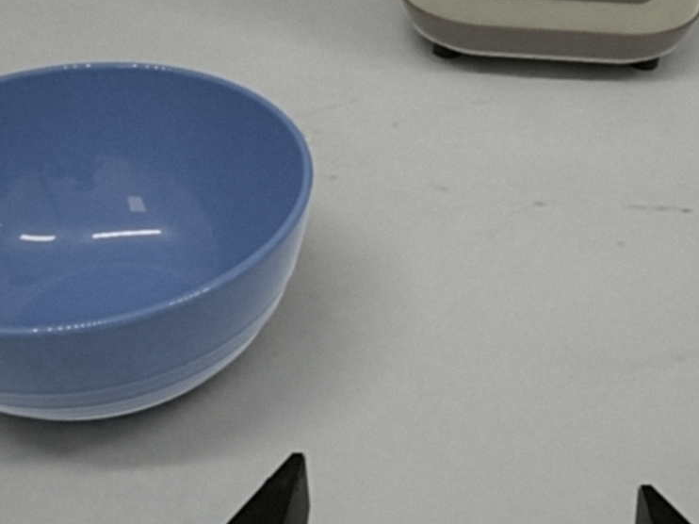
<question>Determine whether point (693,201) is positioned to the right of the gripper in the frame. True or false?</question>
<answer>true</answer>
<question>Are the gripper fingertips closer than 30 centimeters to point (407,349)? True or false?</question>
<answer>true</answer>
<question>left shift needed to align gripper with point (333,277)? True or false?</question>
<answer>true</answer>
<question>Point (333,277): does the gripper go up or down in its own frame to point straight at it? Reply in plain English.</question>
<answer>It's down.</answer>
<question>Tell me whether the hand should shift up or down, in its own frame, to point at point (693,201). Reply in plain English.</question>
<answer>In the tool frame, the vertical direction toward point (693,201) is down.</answer>
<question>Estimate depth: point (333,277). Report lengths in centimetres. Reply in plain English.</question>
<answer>Roughly 36.6 centimeters.</answer>
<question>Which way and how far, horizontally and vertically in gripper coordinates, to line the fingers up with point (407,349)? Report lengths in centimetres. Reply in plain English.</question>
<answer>The gripper should go 2.2 centimeters left and 8.3 centimeters down.</answer>
